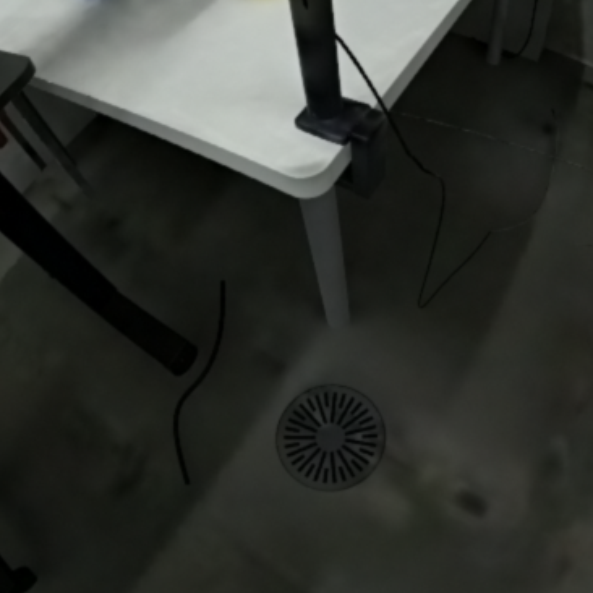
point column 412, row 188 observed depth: 107.6 cm
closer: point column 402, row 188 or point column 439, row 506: Point column 439, row 506
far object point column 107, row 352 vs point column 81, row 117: Point column 81, row 117
